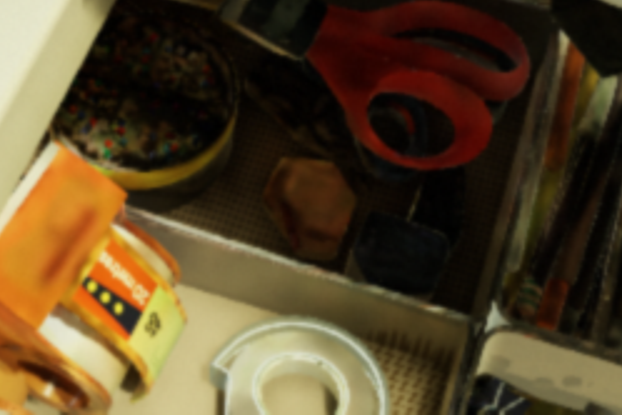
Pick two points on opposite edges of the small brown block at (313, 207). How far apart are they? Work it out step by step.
True size ≈ 3.8 cm
Opposite edges: (265, 189), (349, 222)
Size in the image = √((349 − 265)² + (222 − 189)²) = 90 px
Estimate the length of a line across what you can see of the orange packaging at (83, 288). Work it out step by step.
True size ≈ 6.9 cm
Opposite edges: (22, 374), (131, 222)
Size in the image = √((131 − 22)² + (374 − 222)²) = 187 px
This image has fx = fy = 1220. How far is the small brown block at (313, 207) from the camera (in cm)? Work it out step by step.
Distance from the camera = focal length × true size ÷ size in the image = 1220 × 3.8 ÷ 90 = 51.5 cm
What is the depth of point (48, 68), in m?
0.330
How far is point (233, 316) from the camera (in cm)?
49.4
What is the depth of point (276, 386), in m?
0.479
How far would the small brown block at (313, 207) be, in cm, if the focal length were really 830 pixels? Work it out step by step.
Distance from the camera = focal length × true size ÷ size in the image = 830 × 3.8 ÷ 90 = 35.0 cm
